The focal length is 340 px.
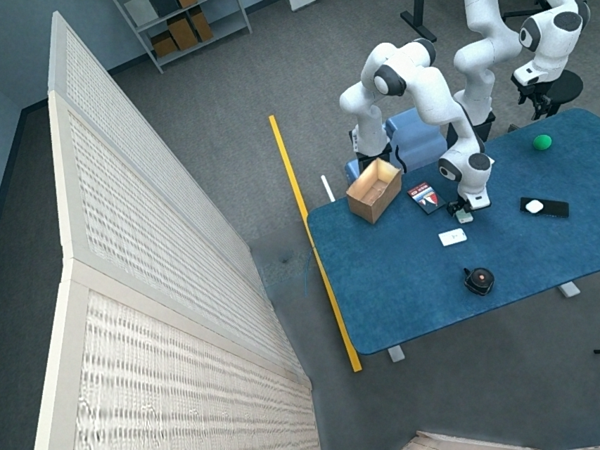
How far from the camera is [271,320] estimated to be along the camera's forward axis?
1910 millimetres

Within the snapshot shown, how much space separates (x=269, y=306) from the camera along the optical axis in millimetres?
2097

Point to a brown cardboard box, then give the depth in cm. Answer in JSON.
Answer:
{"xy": [386, 181], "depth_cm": 160.8}

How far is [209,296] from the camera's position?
3.424 ft

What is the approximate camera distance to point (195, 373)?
741 mm

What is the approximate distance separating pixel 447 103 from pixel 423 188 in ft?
1.669

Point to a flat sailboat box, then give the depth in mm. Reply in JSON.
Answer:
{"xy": [423, 200], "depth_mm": 1507}

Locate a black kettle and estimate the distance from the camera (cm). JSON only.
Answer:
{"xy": [483, 291], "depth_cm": 124.9}

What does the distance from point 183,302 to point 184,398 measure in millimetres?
225

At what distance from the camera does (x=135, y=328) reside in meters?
0.590

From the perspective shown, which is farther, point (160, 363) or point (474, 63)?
point (474, 63)

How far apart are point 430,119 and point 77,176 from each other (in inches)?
40.38

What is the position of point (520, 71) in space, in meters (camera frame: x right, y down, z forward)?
(0.717, -0.501, 1.114)

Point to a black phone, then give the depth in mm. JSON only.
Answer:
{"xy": [558, 207], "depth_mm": 1361}

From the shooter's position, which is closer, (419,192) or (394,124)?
(419,192)

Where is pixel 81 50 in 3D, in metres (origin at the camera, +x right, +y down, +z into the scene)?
(-0.739, -0.592, 1.115)

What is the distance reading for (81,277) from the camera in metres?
0.500

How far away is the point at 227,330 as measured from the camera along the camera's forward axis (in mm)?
1012

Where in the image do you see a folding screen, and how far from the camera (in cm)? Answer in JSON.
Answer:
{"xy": [148, 379], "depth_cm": 57.9}

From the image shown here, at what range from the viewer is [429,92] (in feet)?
3.498

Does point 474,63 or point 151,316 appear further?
point 474,63

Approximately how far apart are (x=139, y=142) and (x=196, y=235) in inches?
16.12
